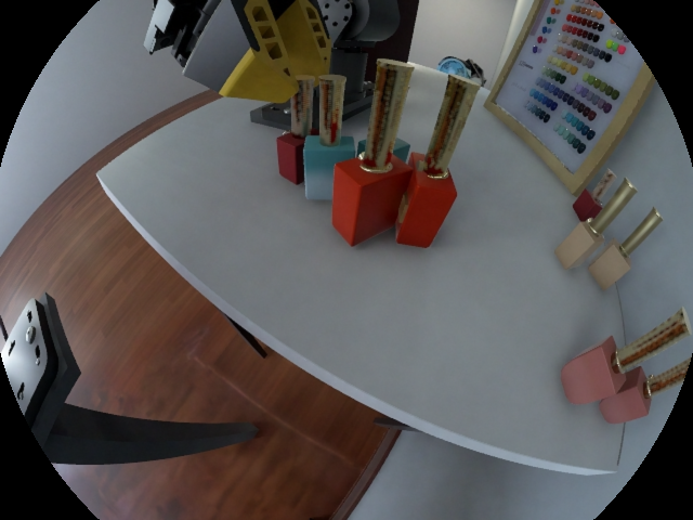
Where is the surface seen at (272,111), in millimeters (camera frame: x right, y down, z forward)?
(-74, -149, 209)

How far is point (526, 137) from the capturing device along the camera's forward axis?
0.311 m

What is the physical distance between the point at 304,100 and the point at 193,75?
7.1 cm

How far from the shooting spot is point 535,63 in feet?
0.831

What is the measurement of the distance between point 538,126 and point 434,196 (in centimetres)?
38.7

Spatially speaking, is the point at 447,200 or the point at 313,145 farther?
the point at 313,145

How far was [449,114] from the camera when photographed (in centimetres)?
8.9

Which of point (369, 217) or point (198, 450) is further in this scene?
point (198, 450)

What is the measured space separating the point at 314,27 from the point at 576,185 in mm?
366

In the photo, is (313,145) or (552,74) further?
(552,74)

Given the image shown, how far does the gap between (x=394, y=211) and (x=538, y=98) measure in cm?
41.6

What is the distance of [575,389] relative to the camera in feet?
0.281

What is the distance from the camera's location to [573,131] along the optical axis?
0.222m

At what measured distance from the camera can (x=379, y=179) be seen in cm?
11.0

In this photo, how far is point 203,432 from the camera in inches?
12.26

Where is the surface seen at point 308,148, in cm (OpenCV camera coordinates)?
(-2.2, -6.4, 13.2)

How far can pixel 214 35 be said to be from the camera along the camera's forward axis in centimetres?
7.1
